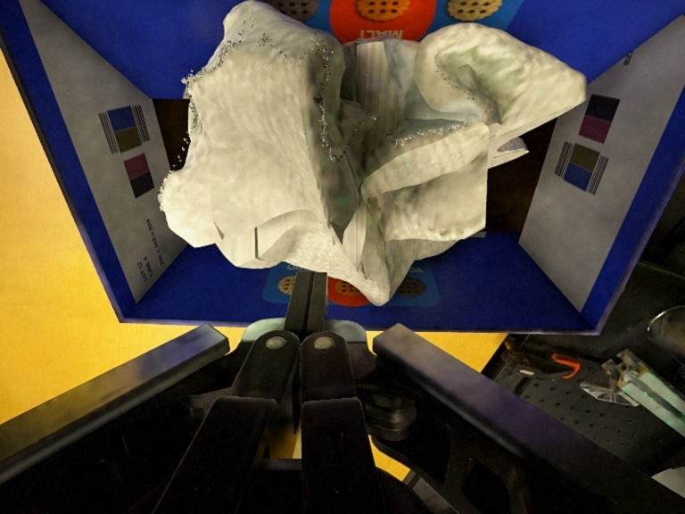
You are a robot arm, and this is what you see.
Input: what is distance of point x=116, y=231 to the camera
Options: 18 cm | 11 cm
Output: 18 cm
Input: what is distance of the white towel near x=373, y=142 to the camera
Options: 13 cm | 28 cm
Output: 13 cm
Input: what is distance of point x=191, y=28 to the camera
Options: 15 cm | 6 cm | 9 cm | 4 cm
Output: 15 cm
